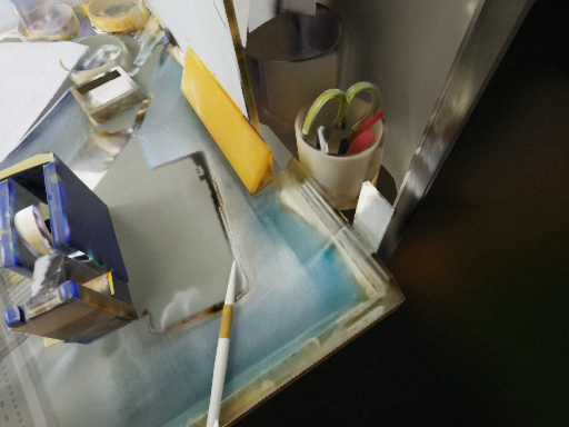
**How much more depth does the point at column 118, row 251 have than the box at column 68, row 293 (millimeters)?**
Around 93 mm deeper.

**What's the distance from my viewpoint to the yellow block at column 219, row 111 (millimeters)?**
That's 330 mm.

**Which one's further back, the point at column 225, row 62 or the point at column 336, row 200?**
My answer is the point at column 336, row 200.

